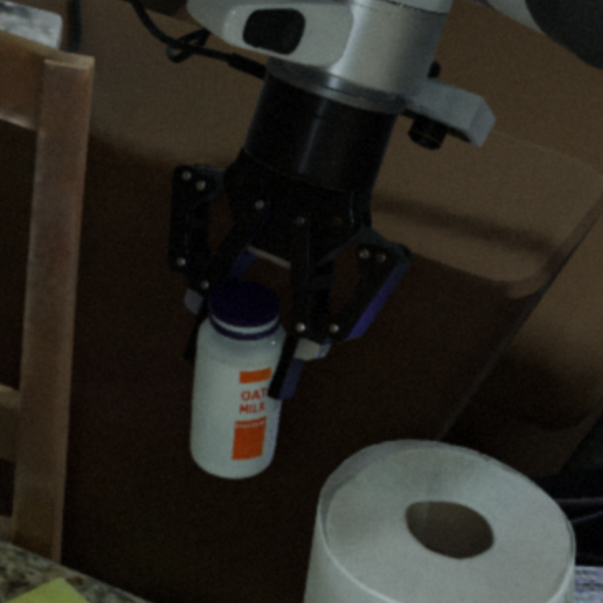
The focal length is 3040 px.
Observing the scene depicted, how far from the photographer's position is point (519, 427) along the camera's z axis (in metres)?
3.170

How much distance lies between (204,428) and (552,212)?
118.7 cm

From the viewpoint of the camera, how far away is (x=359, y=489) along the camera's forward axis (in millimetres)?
1611

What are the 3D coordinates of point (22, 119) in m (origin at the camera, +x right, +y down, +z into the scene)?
(-0.214, -0.140, 2.333)

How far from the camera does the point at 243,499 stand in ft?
10.018

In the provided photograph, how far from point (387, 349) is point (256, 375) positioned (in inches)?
47.00

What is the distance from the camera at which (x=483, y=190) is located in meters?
2.824

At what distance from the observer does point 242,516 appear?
10.074 ft

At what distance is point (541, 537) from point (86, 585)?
1.451 feet

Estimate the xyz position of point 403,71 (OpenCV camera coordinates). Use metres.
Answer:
(0.054, -0.120, 1.590)

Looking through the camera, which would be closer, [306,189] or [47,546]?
[306,189]

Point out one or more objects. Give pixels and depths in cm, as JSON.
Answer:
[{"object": "white bottle", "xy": [222, 359], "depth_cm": 163.0}]

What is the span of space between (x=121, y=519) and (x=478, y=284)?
0.612 metres

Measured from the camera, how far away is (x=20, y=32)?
292.7cm

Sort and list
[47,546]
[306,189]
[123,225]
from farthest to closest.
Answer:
[123,225] > [47,546] > [306,189]

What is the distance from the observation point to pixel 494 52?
3.448 m

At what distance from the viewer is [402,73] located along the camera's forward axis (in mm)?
1590

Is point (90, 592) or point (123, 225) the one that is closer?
point (90, 592)
